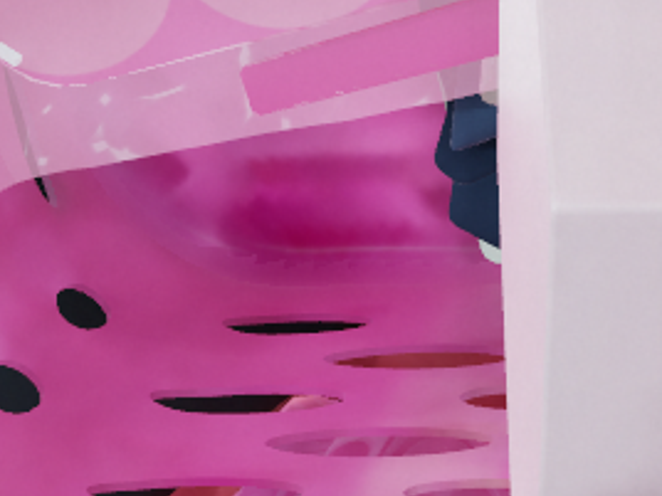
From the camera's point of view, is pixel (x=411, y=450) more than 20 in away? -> No
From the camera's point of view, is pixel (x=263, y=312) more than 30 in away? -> No
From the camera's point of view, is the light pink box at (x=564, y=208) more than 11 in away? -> No
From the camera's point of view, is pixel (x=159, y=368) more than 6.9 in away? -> Yes
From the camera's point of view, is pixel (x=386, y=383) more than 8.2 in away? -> Yes
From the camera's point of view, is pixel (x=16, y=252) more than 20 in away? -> No
